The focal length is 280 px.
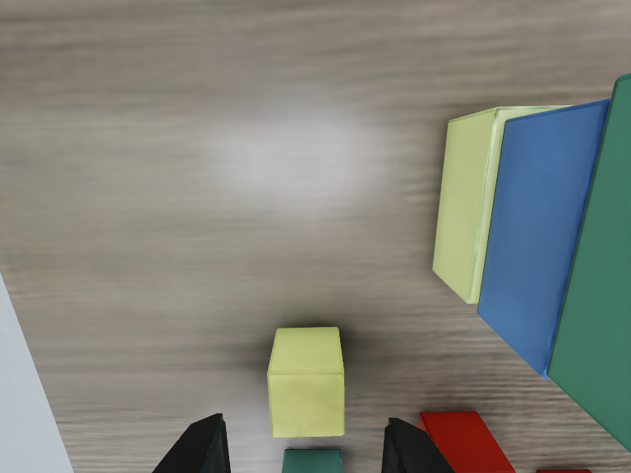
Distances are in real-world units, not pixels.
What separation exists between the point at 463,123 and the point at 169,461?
5.17 inches

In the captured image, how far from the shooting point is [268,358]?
131mm

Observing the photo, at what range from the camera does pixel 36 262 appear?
0.385 ft

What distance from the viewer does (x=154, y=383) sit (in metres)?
0.134

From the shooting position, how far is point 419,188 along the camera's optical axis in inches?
4.31

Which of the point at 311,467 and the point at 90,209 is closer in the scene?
the point at 90,209

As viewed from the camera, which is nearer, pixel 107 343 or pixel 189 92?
pixel 189 92

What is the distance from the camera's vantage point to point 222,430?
8.4 centimetres

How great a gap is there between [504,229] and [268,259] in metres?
0.084

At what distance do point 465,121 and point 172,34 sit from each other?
10.3 cm

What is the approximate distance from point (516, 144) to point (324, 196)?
62mm

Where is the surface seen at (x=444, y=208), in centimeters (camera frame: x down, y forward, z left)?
(-1.1, 10.6, -4.9)

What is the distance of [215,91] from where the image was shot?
100 millimetres

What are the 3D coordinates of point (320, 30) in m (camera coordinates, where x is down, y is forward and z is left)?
(-0.071, 0.095, -0.002)

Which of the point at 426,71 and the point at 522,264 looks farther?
the point at 426,71

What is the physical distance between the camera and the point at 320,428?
0.345ft

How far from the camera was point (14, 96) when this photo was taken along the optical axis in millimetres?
100
